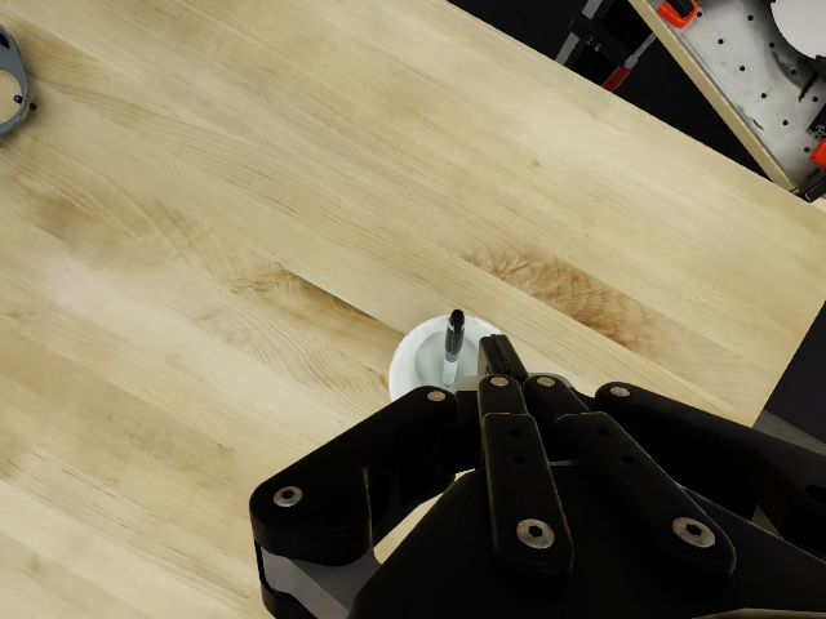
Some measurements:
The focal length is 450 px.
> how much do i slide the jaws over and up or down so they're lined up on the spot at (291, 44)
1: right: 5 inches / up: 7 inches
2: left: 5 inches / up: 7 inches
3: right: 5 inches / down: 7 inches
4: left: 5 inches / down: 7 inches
2
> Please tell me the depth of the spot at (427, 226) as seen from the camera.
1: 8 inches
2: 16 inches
2
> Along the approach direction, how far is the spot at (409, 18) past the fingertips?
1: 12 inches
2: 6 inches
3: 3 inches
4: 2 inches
1
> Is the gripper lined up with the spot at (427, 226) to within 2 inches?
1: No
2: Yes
2
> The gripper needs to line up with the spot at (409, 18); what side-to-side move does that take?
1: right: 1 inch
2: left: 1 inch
2
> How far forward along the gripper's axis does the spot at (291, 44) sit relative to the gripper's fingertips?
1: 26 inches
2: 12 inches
2
